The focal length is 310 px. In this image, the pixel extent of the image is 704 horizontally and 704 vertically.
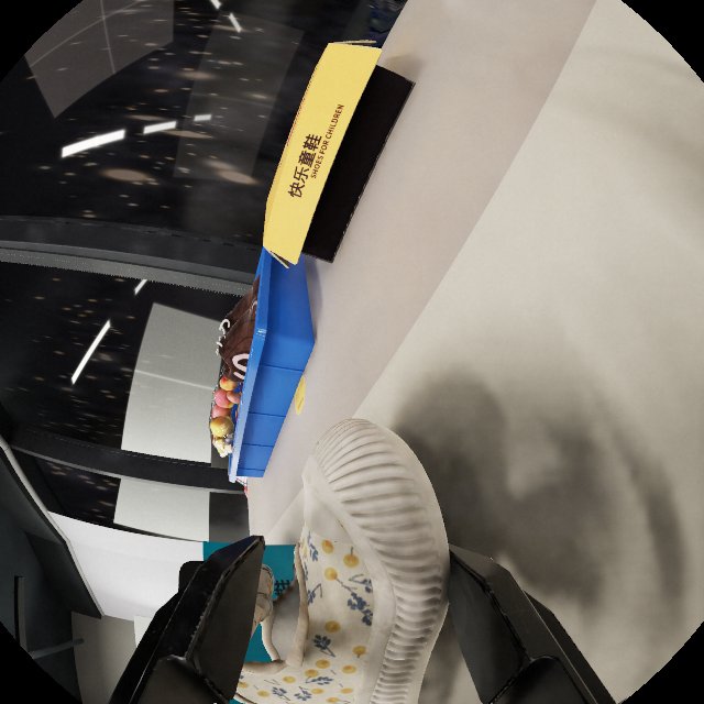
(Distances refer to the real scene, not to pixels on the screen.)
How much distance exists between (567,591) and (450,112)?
0.226 metres

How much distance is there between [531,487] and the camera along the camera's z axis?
0.074 m

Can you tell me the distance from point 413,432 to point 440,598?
79 mm

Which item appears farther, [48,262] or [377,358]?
[48,262]

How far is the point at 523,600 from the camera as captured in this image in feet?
0.136

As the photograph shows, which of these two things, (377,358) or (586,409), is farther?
(377,358)

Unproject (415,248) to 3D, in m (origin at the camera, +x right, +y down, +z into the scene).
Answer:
(0.035, -0.057, 0.159)

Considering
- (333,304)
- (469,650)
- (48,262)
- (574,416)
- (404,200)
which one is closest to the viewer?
(469,650)

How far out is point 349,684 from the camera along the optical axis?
0.198 feet

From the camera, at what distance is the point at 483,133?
0.364 ft

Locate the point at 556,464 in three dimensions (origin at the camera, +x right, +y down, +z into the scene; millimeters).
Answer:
(57, 32, 69)

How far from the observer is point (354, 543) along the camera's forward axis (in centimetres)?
7.6

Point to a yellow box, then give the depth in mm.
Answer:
(341, 133), 190 mm

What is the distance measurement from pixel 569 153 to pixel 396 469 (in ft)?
0.380

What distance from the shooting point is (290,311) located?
327 millimetres

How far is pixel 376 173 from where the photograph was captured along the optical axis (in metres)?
0.228

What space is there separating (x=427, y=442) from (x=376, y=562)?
0.206 feet

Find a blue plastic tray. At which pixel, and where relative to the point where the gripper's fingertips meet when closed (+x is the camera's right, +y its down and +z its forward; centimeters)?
(288, 300), offset (-7.4, -11.8, 26.1)

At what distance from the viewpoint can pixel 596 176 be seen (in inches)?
2.39
